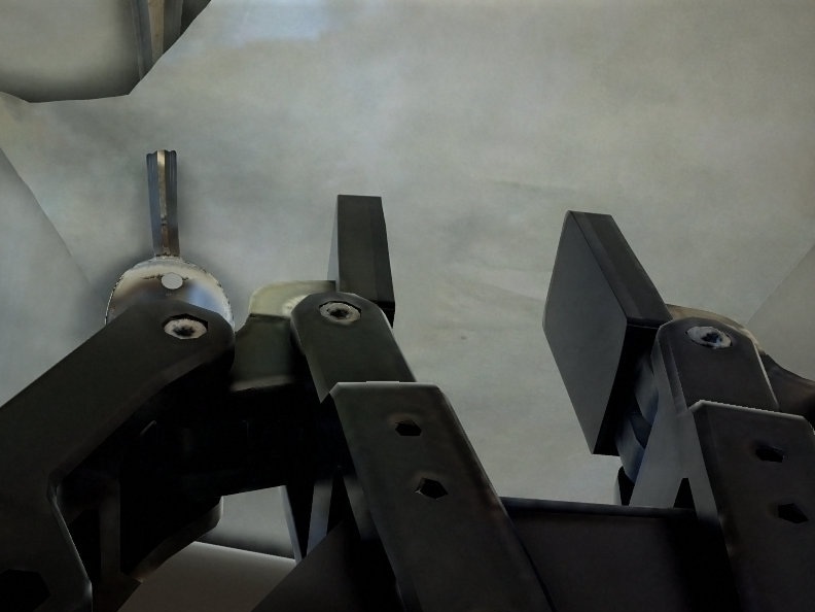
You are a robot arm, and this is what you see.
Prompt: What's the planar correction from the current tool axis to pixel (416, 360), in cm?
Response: right: 0.7 centimeters, down: 8.5 centimeters

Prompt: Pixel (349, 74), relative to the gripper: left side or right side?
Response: left

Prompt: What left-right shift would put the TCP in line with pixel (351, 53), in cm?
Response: left: 1.6 centimeters

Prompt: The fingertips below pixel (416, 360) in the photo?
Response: no

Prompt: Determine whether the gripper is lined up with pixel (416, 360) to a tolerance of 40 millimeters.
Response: no

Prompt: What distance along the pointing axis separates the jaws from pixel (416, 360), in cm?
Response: approx. 10.7 centimeters

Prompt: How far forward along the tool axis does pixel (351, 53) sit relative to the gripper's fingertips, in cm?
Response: approx. 7.2 centimeters

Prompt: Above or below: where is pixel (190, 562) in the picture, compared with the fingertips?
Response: below

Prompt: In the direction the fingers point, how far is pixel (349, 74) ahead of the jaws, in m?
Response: approx. 0.073 meters

